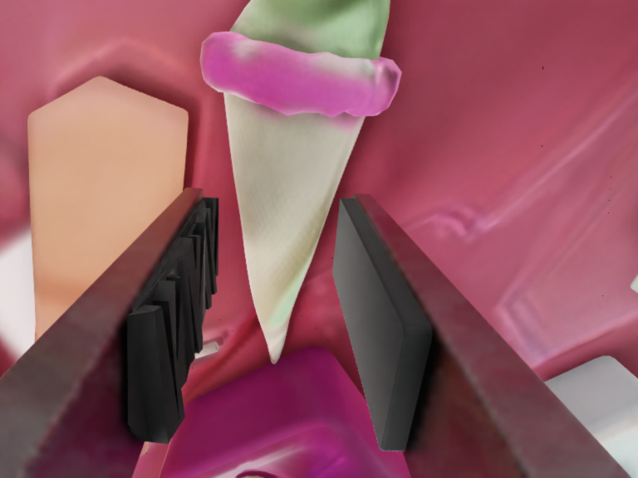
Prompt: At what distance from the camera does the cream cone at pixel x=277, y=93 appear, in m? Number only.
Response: 0.066

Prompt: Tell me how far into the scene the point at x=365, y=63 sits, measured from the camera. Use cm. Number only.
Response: 6.9

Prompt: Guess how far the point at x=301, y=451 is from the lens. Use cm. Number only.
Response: 9.5

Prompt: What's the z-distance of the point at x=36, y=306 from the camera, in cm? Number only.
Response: 10.8

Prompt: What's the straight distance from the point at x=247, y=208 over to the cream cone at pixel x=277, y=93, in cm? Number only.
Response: 2.8

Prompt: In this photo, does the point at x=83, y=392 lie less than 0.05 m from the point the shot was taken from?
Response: yes

